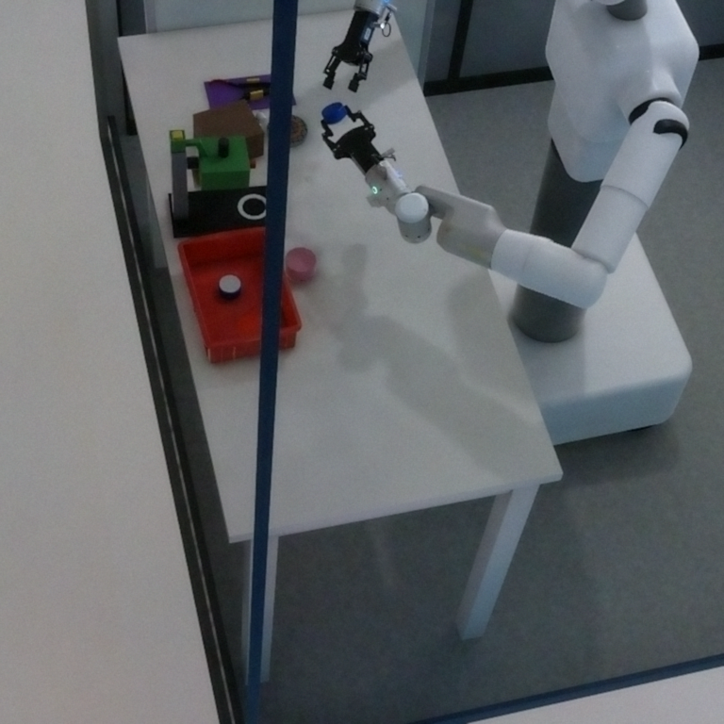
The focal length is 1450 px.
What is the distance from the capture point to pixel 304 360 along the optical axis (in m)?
2.649

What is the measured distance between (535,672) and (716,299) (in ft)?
3.819

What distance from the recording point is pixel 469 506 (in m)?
3.349

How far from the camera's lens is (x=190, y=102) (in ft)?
9.768

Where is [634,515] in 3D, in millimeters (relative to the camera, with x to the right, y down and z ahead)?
(635, 357, 3371)

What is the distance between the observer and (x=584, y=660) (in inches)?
124.48

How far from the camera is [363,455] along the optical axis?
2548mm

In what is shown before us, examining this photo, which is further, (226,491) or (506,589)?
(506,589)

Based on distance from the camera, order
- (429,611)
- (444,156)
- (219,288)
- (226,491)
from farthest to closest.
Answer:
1. (429,611)
2. (444,156)
3. (219,288)
4. (226,491)

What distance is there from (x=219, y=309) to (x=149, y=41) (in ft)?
2.340

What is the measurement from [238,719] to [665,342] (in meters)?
1.279

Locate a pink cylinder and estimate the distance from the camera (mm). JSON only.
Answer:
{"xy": [298, 260], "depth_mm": 2729}

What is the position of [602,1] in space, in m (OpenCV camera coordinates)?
(0.404, -0.605, 2.429)

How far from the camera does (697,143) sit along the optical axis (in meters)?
4.040

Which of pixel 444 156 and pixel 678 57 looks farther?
pixel 444 156

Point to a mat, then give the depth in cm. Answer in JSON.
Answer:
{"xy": [227, 92], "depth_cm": 299.5}

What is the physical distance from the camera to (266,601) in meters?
2.729

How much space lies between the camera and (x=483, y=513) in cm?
334.3

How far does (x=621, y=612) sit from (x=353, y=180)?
1.149 metres
